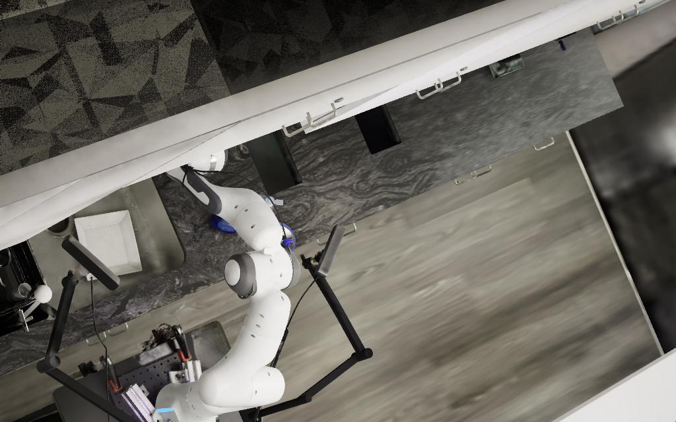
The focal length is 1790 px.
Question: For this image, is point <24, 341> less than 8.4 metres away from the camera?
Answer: yes

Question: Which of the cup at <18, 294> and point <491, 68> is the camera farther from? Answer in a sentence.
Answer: Point <491, 68>, it's more distant.

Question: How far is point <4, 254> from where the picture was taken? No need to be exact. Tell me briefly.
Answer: Approximately 4.7 metres.

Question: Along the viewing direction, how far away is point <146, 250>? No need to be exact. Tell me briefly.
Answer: About 5.3 metres from the camera.

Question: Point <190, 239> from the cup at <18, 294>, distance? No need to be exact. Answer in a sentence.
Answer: It comes to 0.7 metres.

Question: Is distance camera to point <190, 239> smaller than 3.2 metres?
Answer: no

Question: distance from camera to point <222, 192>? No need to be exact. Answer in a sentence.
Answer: That's 4.8 metres.

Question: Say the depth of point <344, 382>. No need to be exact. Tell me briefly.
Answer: 6.5 metres from the camera.

